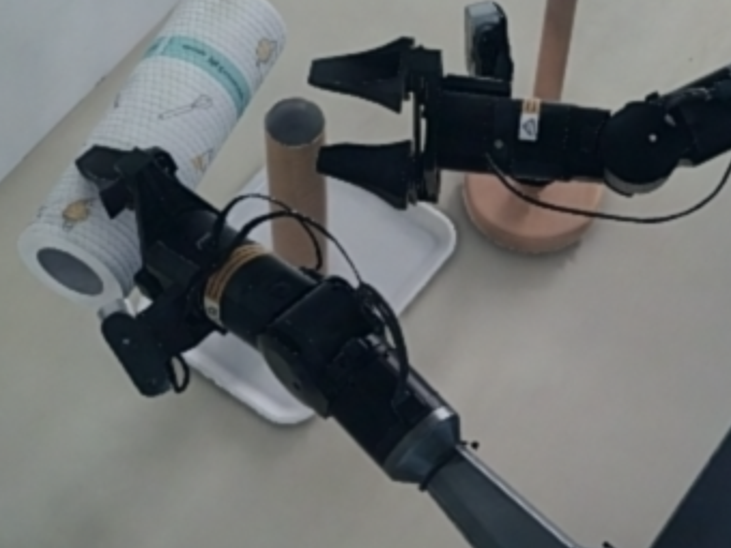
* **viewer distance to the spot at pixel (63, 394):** 1.78 m
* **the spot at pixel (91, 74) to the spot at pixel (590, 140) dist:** 0.68 m
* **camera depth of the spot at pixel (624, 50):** 1.97 m
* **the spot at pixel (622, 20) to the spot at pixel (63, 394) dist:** 0.67 m
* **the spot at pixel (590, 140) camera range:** 1.40 m
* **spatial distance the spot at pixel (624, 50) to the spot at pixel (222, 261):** 0.82 m
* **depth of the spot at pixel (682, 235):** 1.86 m
